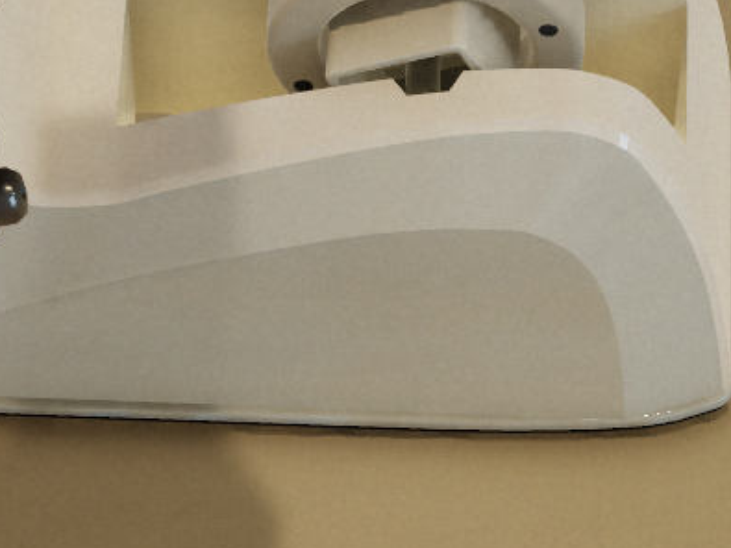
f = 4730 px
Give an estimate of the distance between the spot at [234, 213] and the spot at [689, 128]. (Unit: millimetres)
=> 57 mm.
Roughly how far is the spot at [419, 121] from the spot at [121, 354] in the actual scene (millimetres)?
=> 54 mm.
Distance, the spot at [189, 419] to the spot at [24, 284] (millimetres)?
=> 31 mm.
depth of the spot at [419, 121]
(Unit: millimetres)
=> 564 mm.
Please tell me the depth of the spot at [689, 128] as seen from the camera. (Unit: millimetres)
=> 580 mm.
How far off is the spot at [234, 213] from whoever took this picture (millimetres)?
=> 572 mm.
